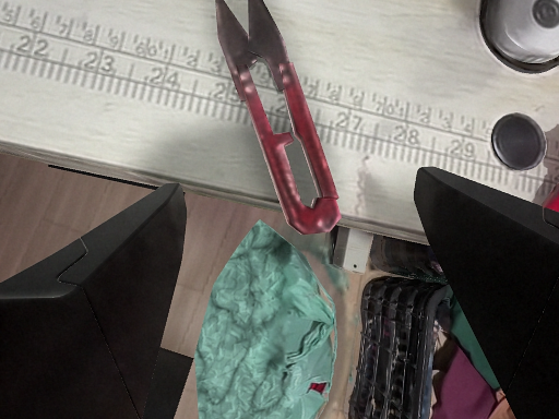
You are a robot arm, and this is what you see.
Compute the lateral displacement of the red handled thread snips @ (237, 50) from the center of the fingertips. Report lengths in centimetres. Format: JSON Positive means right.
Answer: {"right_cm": -1.9}
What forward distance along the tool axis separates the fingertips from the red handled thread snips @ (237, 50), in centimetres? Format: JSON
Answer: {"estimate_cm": 7.0}
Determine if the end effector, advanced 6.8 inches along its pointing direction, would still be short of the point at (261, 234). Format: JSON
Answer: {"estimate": true}
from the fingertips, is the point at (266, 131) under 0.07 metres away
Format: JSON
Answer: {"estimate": true}
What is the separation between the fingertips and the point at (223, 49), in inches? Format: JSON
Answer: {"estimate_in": 3.1}
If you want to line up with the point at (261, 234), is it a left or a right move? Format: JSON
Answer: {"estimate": "left"}
